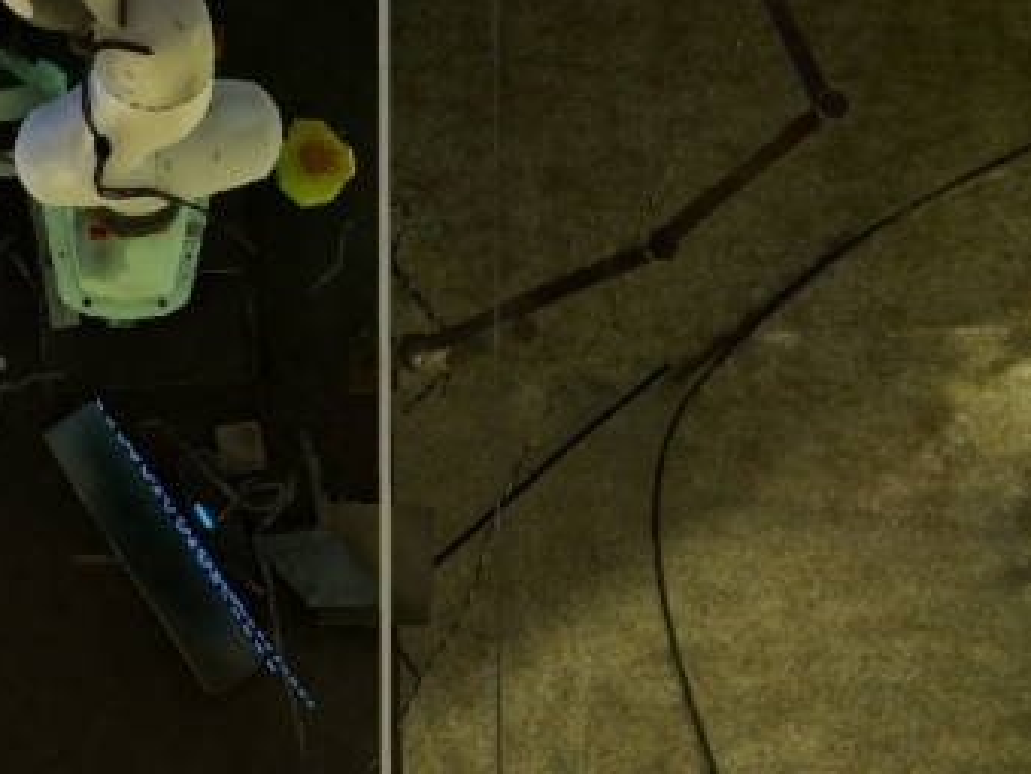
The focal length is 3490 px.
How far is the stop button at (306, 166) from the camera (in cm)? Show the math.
True span ≈ 8.4 cm
Endpoints: (282, 192), (337, 136)
Span in pixels = sqrt((337 - 282)^2 + (192 - 136)^2) = 78 px
Distance from the camera = focal length * true span / span in pixels = 3490 * 8.4 / 78 = 375.8 cm
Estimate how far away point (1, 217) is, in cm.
373.7
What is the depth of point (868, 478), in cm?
457.6
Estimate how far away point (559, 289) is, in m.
3.479
